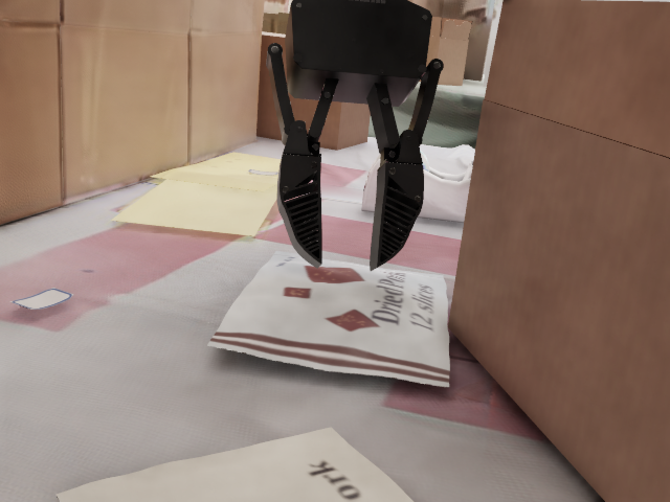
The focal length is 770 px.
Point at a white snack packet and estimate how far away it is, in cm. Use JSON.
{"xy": [262, 320], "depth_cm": 41.8}
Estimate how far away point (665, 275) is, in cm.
27.2
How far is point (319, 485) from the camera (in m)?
0.279
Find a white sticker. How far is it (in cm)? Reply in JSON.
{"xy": [37, 301], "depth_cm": 43.5}
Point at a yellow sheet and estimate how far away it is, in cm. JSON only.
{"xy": [215, 169], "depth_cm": 81.7}
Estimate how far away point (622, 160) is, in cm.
29.8
